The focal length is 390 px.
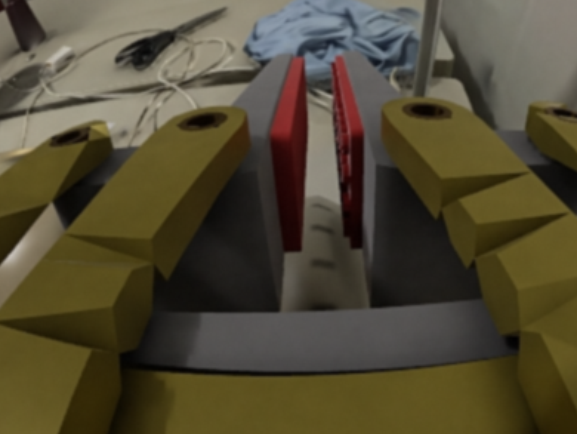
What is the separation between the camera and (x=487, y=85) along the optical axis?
64.2 cm

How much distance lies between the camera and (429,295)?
0.169ft

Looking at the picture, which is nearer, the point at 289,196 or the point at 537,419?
the point at 537,419

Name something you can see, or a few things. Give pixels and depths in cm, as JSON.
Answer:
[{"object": "black-handled scissors", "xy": [162, 40], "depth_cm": 54.6}, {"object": "dark red cone", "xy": [31, 27], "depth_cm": 62.4}]

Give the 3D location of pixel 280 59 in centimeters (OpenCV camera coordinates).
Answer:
(-0.3, -3.9, 9.3)

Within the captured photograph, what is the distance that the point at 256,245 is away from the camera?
0.158 feet

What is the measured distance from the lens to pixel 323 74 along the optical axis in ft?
1.384

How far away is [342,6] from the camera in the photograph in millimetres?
502

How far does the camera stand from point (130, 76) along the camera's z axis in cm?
52.4

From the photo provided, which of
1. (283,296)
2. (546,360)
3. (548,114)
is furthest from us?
(283,296)

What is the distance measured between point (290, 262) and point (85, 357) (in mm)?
81

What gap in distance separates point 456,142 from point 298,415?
28 millimetres

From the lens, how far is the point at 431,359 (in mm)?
22

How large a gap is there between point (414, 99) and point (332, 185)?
32.4 centimetres

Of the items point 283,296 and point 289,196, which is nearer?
point 289,196

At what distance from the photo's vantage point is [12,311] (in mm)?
21

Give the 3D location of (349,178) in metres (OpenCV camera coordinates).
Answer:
(0.009, -0.006, 0.058)
